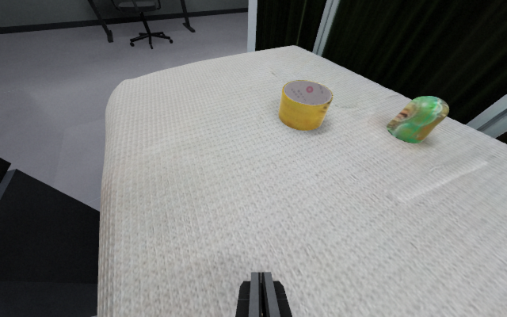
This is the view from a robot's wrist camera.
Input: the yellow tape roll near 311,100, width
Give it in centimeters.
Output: ~7.9 cm
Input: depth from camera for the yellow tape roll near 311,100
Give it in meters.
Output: ~0.322 m
